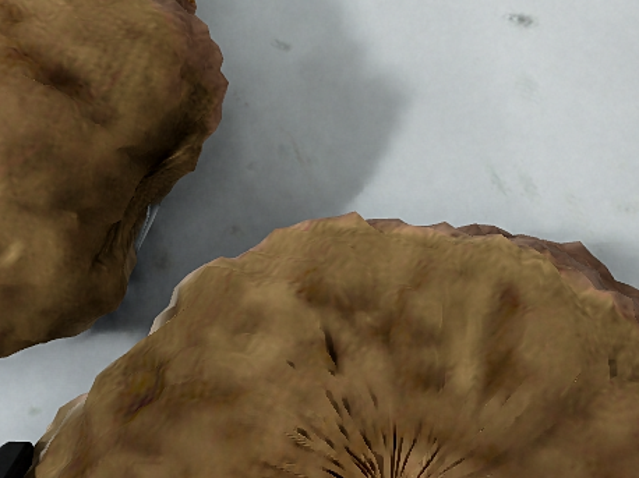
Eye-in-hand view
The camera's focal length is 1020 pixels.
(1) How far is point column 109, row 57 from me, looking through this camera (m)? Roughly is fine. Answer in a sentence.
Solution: The distance between the lens and point column 109, row 57 is 0.13 meters.
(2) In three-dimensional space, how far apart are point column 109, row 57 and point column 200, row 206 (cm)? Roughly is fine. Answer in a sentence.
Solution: The distance of point column 109, row 57 from point column 200, row 206 is about 5 centimeters.
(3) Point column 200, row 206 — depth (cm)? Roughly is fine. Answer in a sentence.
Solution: From the viewpoint of this photo, point column 200, row 206 is 18 centimeters away.
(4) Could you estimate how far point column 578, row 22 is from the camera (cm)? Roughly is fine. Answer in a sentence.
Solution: The depth of point column 578, row 22 is 19 centimeters.
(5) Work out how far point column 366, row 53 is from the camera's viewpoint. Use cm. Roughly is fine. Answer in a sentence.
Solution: From the lens, point column 366, row 53 is about 19 centimeters away.
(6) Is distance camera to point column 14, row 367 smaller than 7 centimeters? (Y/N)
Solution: N
